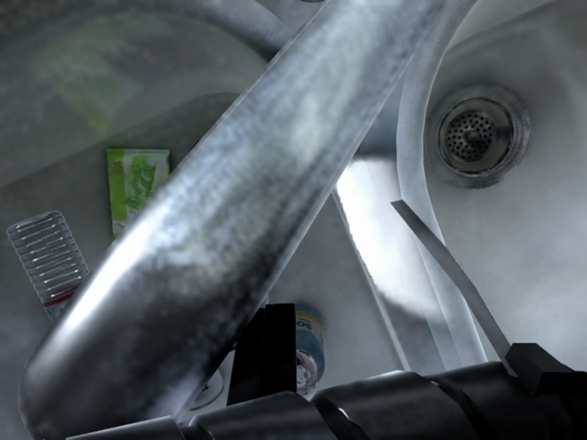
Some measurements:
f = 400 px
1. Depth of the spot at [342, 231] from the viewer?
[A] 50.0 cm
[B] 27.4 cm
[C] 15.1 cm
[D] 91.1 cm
[A] 50.0 cm
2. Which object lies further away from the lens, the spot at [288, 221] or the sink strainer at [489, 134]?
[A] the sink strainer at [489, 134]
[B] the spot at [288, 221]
[A] the sink strainer at [489, 134]
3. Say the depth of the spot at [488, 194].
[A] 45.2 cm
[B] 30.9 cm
[A] 45.2 cm
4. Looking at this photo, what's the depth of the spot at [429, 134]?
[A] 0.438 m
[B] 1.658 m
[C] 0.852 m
[A] 0.438 m
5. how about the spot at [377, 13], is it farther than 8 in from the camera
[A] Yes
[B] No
[B] No
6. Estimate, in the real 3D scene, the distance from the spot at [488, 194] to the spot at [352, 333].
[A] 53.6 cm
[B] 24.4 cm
[B] 24.4 cm
